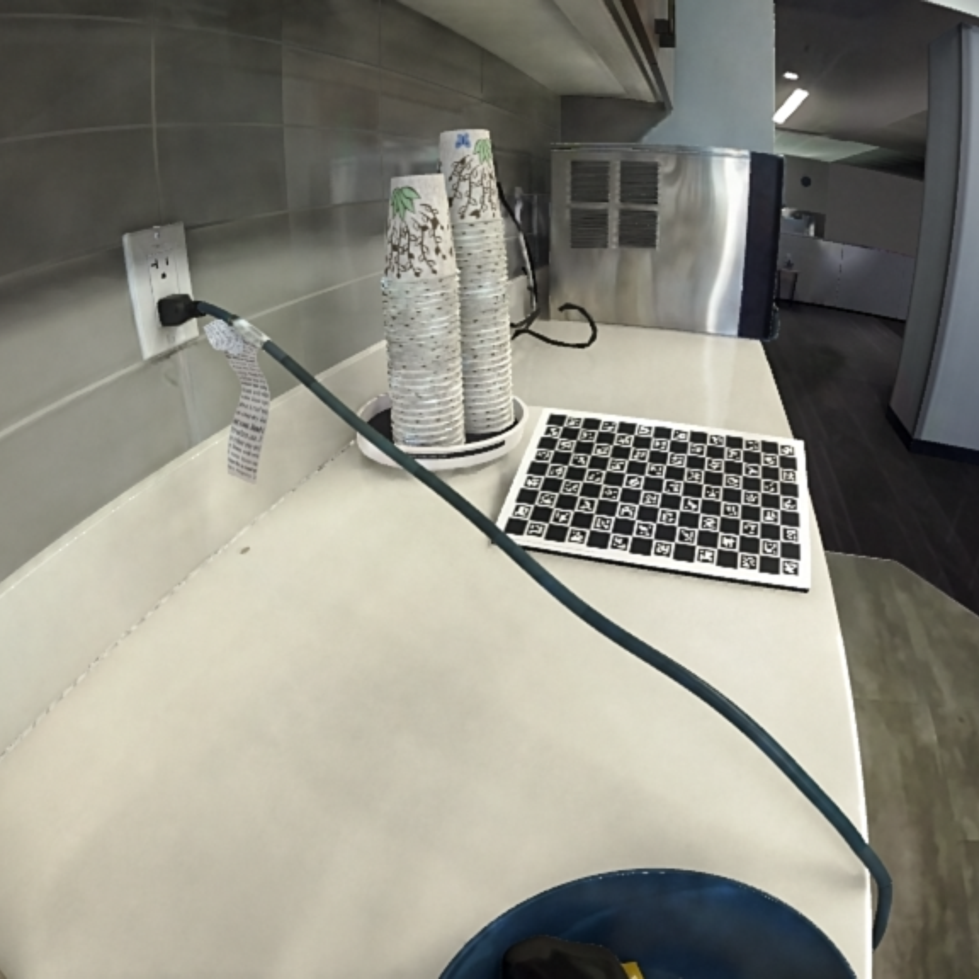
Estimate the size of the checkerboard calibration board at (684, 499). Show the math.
Physical span ≈ 29.8 cm
Opposite edges: (516, 475), (808, 517)
Apparent span = sqrt((808 - 516)^2 + (517 - 475)^2) = 295 px
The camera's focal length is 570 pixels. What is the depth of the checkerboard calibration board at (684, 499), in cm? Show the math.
Depth = focal length * physical span / apparent span = 570 * 29.8 / 295 = 57.6 cm
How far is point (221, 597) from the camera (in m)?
0.46
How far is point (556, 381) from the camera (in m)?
0.96
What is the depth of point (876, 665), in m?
1.45
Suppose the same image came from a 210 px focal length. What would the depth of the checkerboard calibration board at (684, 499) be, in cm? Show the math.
Depth = focal length * physical span / apparent span = 210 * 29.8 / 295 = 21.2 cm
